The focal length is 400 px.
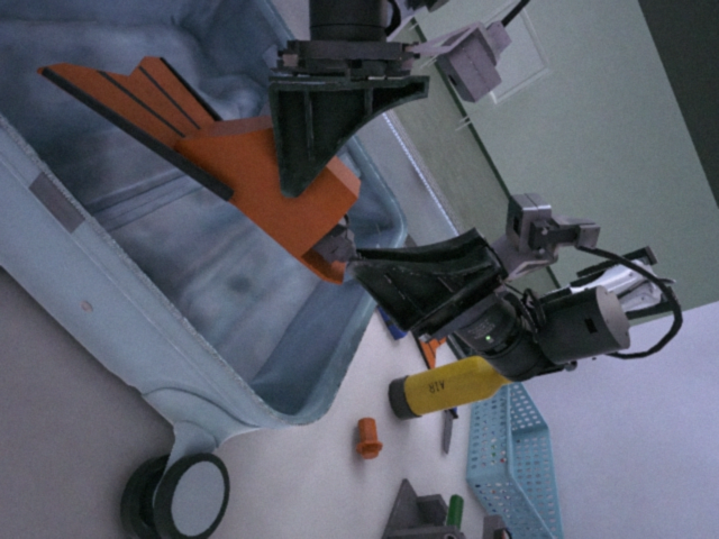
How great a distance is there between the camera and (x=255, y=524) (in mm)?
351

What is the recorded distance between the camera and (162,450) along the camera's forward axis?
12.36 inches

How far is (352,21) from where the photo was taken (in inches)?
10.46

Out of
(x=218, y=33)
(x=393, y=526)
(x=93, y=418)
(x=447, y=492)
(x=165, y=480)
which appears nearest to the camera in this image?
(x=165, y=480)

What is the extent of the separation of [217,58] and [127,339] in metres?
0.450

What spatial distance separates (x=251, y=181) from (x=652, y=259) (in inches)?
21.03

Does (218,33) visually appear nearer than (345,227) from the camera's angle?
No

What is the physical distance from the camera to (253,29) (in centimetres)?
53.3

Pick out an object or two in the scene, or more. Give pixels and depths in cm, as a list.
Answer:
- bottle (410, 392): 57.7 cm
- blue basket (497, 417): 75.3 cm
- plug (366, 429): 49.5 cm
- fin (216, 154): 29.0 cm

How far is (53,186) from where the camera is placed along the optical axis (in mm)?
209

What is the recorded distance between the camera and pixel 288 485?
15.52 inches

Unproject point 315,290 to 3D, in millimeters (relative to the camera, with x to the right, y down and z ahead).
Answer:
(-60, 28, 535)

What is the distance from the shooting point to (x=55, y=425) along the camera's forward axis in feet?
0.876

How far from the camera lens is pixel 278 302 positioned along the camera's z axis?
0.474 m

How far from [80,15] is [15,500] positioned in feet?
1.392

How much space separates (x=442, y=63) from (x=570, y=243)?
174mm

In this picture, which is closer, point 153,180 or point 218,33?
point 153,180

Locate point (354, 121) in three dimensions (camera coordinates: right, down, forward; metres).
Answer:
(-0.004, -0.103, 0.276)
